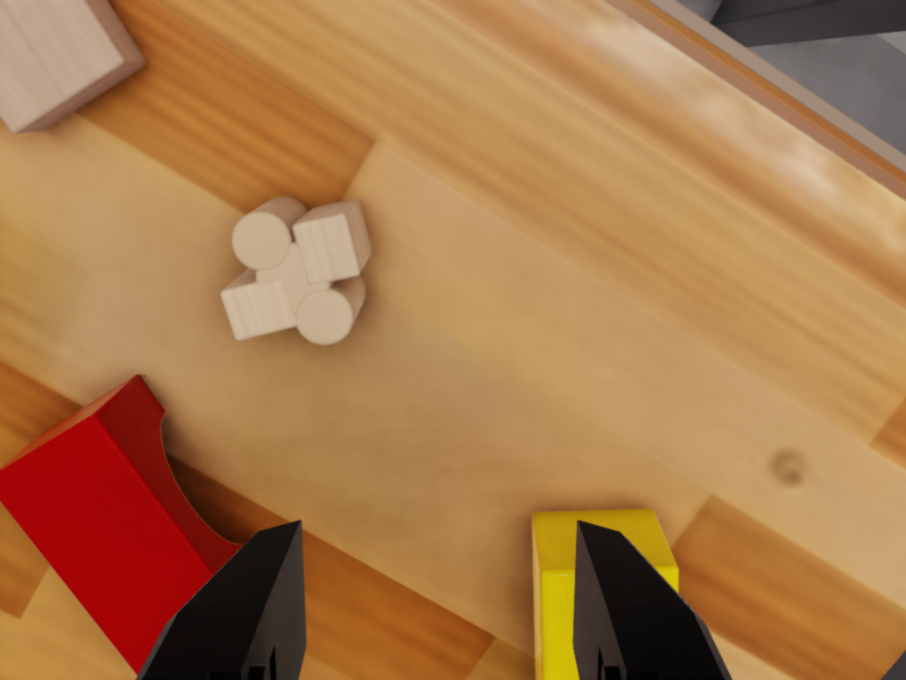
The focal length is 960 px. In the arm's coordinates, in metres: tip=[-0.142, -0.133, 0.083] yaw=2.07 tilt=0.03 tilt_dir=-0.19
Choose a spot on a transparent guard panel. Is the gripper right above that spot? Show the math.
Transparent guard panel: at (691, 24)
Going straight down, the gripper lands at: (447, 459)
Gap right in the image ≈ 0.047 m
Gap up in the image ≈ 0.099 m
Image right, in the arm's axes = (cos(yaw), sin(yaw)) = (cos(2.07), sin(2.07)) = (-0.479, 0.878)
Image up, in the arm's axes = (-sin(yaw), cos(yaw)) = (-0.878, -0.479)
Move = gap right × image right + gap up × image up = 0.047 × (-0.479, 0.878) + 0.099 × (-0.878, -0.479) = (-0.109, -0.006) m
Goal = tip + move = (-0.142, -0.133) + (-0.109, -0.006) = (-0.251, -0.139) m
Length of the move = √((-0.109)² + (-0.006)²) = 0.109 m
Lined up (within 0.02 m)? 0.109 ≥ 0.02, so no
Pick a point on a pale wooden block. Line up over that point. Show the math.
Pale wooden block: at (289, 239)
Going straight down, the gripper lands at: (447, 459)
Gap right in the image ≈ -0.030 m
Gap up in the image ≈ 0.058 m
Image right, in the arm's axes = (cos(yaw), sin(yaw)) = (cos(2.07), sin(2.07)) = (-0.479, 0.878)
Image up, in the arm's axes = (-sin(yaw), cos(yaw)) = (-0.878, -0.479)
Move = gap right × image right + gap up × image up = -0.030 × (-0.479, 0.878) + 0.058 × (-0.878, -0.479) = (-0.037, -0.054) m
Goal = tip + move = (-0.142, -0.133) + (-0.037, -0.054) = (-0.179, -0.187) m
Length of the move = √((-0.037)² + (-0.054)²) = 0.065 m
Lined up before the move (within 0.02 m)? 0.065 ≥ 0.02, so no
